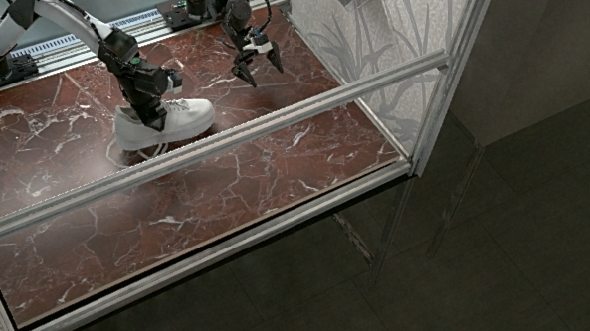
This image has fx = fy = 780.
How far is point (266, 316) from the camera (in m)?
2.730
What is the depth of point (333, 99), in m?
1.767
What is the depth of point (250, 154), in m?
2.154
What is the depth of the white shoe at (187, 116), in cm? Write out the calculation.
Physical size ≈ 10.4 cm
Endpoints: (187, 99), (189, 137)
Size in pixels = √((189 - 187)² + (137 - 99)²) = 38 px
Depth = focal length × physical size / size in pixels = 780 × 10.4 / 38 = 213.5 cm
